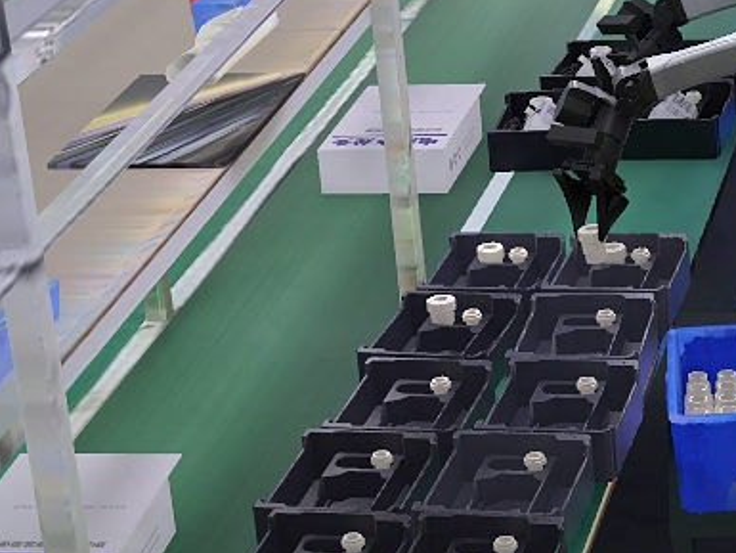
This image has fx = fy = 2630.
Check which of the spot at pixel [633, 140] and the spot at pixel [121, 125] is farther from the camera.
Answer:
the spot at pixel [633, 140]
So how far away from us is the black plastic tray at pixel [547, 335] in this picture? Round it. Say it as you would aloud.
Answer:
four hundred twenty-two centimetres
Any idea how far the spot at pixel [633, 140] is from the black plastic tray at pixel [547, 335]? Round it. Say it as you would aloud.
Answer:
eighty-seven centimetres
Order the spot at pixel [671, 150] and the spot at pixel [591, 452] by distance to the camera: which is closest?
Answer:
the spot at pixel [591, 452]
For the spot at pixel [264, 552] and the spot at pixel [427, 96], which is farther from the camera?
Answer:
the spot at pixel [427, 96]
